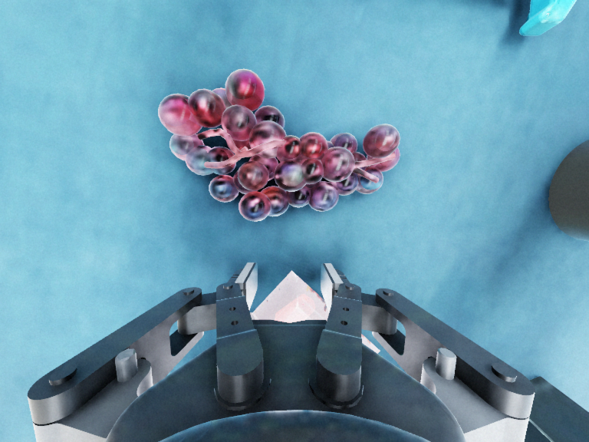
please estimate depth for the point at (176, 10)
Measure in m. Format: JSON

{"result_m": 0.133}

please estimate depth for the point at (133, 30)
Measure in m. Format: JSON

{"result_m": 0.134}

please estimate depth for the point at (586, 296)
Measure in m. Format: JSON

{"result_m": 0.171}

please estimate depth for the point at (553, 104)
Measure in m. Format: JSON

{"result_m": 0.148}

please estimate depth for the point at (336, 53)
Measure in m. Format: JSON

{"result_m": 0.139}

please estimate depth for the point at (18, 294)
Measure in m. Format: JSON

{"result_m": 0.159}

